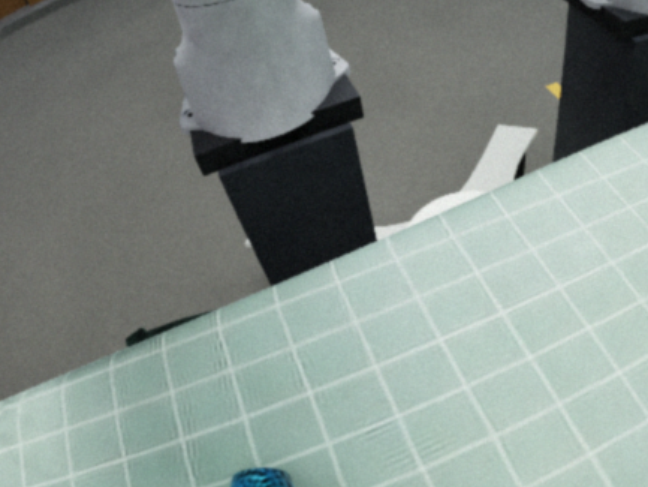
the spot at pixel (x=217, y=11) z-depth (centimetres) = 43.1
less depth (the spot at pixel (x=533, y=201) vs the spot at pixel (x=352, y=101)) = spot at pixel (x=533, y=201)
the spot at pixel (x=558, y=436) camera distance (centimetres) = 30.6
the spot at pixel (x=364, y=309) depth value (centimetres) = 39.9
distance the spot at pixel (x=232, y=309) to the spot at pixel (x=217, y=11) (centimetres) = 24.3
